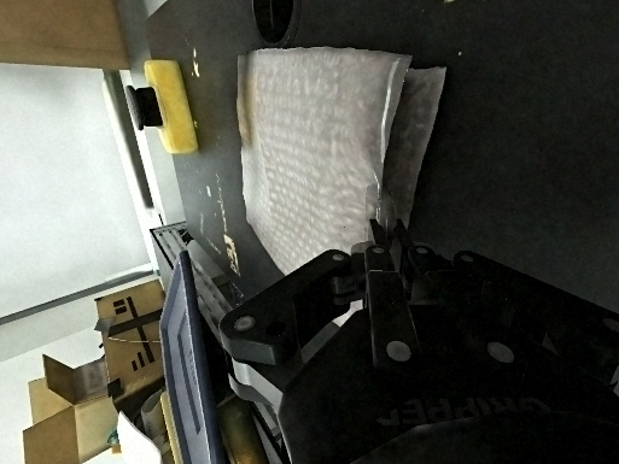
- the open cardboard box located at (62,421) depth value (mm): 730
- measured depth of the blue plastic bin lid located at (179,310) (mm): 608
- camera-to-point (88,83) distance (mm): 946
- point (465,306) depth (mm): 80
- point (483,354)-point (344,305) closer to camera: point (483,354)
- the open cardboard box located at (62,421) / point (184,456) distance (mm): 382
